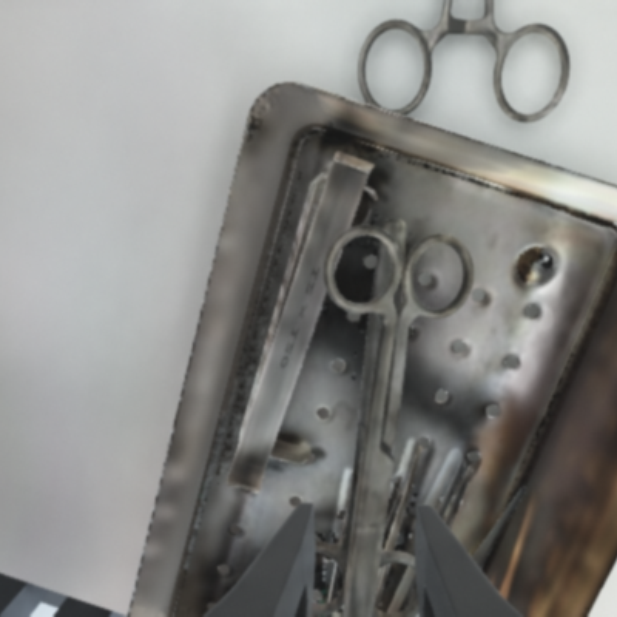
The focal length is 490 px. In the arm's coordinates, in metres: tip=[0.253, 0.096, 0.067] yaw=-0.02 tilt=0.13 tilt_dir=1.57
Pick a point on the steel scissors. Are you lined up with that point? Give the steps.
Steel scissors: pixel (392, 380)
Going straight down, the gripper lands at: (365, 393)
Gap right in the picture ≈ 0.010 m
Gap up in the picture ≈ 0.007 m
Picture right, in the arm's axes = (cos(yaw), sin(yaw)) = (cos(-0.02), sin(-0.02)) = (1.000, -0.020)
Picture up, in the arm's axes = (-sin(yaw), cos(yaw)) = (0.020, 1.000)
Move = gap right × picture right + gap up × picture up = 0.010 × (1.000, -0.020) + 0.007 × (0.020, 1.000) = (0.010, 0.007) m
Target = tip + move = (0.253, 0.096) + (0.010, 0.007) = (0.263, 0.103) m
Length of the move = √(0.010² + 0.007²) = 0.012 m
Lined up (within 0.02 m)? 0.012 < 0.02, so yes
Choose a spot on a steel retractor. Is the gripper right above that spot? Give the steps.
Steel retractor: pixel (278, 391)
Going straight down, the gripper lands at: (365, 393)
Gap right in the picture ≈ -0.030 m
Gap up in the picture ≈ 0.002 m
Picture right, in the arm's axes = (cos(yaw), sin(yaw)) = (cos(-0.02), sin(-0.02)) = (1.000, -0.020)
Picture up, in the arm's axes = (-sin(yaw), cos(yaw)) = (0.020, 1.000)
Move = gap right × picture right + gap up × picture up = -0.030 × (1.000, -0.020) + 0.002 × (0.020, 1.000) = (-0.030, 0.003) m
Target = tip + move = (0.253, 0.096) + (-0.030, 0.003) = (0.223, 0.099) m
Length of the move = √((-0.030)² + 0.003²) = 0.030 m
Lined up (within 0.02 m)? 0.030 ≥ 0.02, so no
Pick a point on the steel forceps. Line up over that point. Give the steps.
Steel forceps: pixel (472, 28)
Going straight down, the gripper lands at: (365, 393)
Gap right in the picture ≈ 0.034 m
Gap up in the picture ≈ 0.119 m
Picture right, in the arm's axes = (cos(yaw), sin(yaw)) = (cos(-0.02), sin(-0.02)) = (1.000, -0.020)
Picture up, in the arm's axes = (-sin(yaw), cos(yaw)) = (0.020, 1.000)
Move = gap right × picture right + gap up × picture up = 0.034 × (1.000, -0.020) + 0.119 × (0.020, 1.000) = (0.036, 0.118) m
Target = tip + move = (0.253, 0.096) + (0.036, 0.118) = (0.289, 0.214) m
Length of the move = √(0.036² + 0.118²) = 0.123 m
Lined up before moving (within 0.02 m)? 0.123 ≥ 0.02, so no
